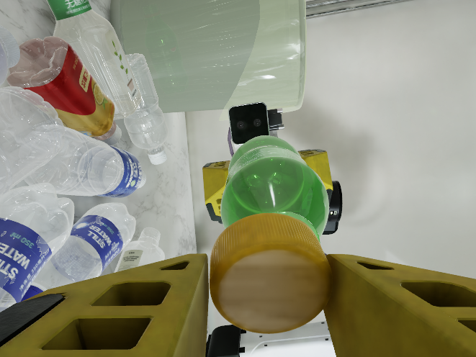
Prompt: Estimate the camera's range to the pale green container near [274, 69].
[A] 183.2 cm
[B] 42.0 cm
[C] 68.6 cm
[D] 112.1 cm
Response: B

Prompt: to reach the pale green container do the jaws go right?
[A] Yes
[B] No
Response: A

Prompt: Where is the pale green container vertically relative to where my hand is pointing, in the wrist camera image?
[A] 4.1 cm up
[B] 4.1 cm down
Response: A

